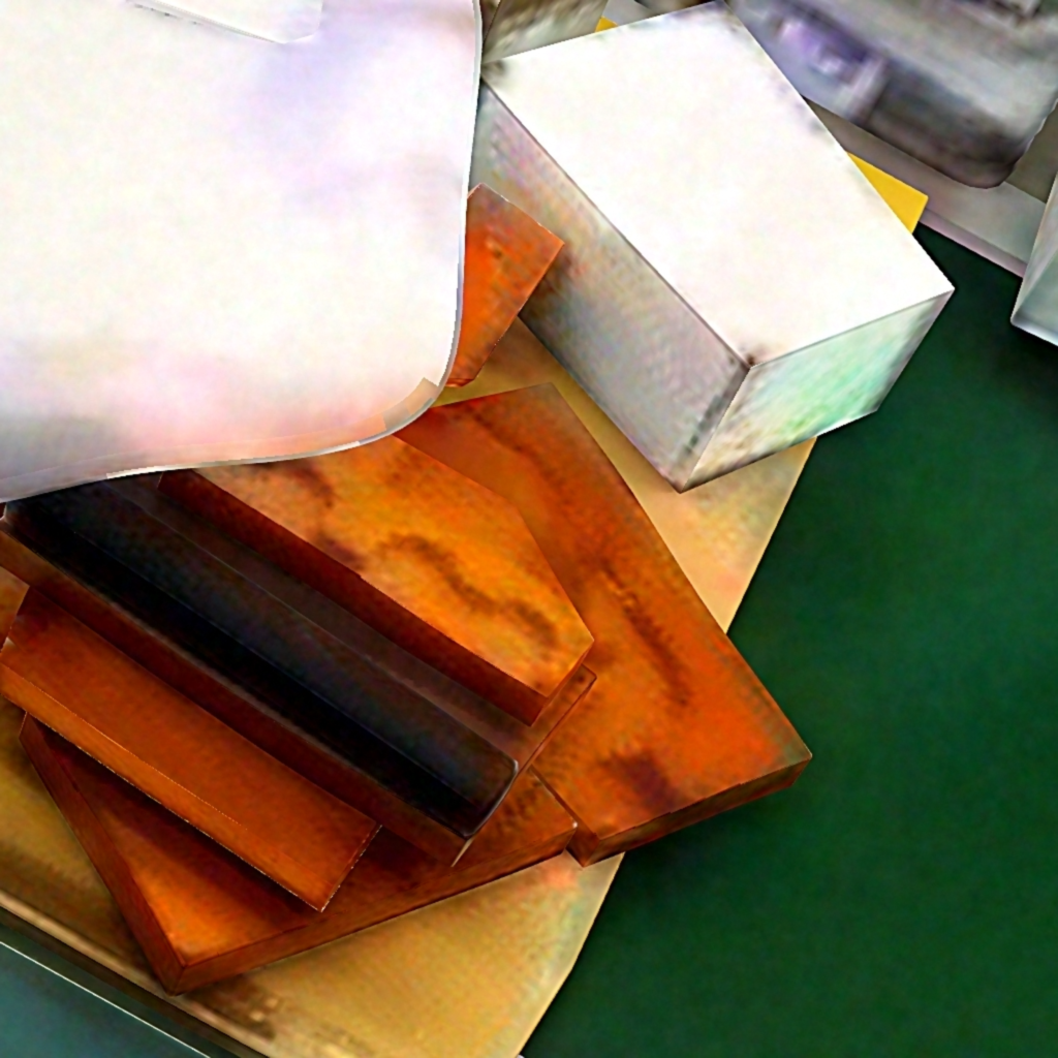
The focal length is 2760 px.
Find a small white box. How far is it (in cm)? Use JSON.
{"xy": [767, 307], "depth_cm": 81.1}
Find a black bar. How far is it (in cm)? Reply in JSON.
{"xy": [242, 636], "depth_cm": 66.5}
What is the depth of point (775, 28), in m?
0.980
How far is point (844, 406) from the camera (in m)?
0.866
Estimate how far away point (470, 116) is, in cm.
77.6
